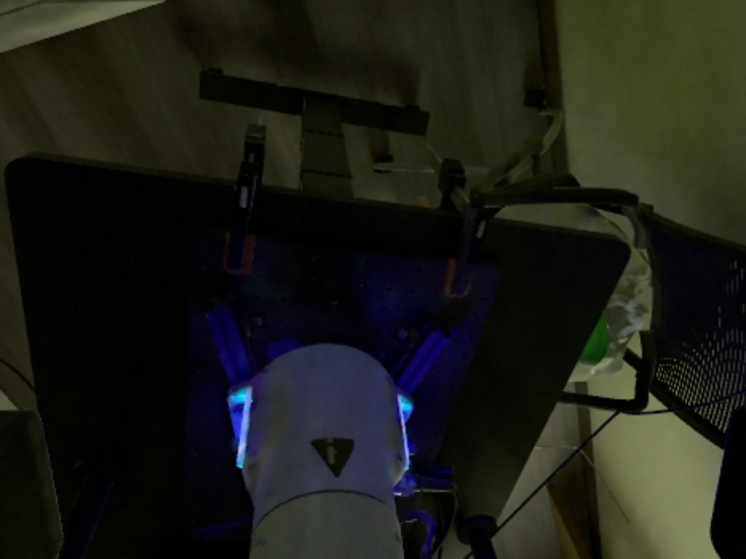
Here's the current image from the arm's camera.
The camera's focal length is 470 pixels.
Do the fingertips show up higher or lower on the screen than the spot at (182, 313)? In the image, the fingertips appear lower than the spot at (182, 313).
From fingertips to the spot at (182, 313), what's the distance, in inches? Close to 17.7 inches.
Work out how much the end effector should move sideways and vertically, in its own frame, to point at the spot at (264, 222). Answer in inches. It's 4.1 inches left and 1.5 inches down.
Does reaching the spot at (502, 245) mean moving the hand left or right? It's right for the spot at (502, 245).
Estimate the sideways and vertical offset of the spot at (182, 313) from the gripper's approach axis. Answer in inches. Move 7.6 inches left and 5.3 inches down.
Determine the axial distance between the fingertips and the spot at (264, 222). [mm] About 367 millimetres, forward only.
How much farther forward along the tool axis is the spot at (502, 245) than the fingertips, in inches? The spot at (502, 245): 15.9 inches.
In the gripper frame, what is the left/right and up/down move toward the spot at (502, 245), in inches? It's 5.1 inches right and 2.7 inches down.
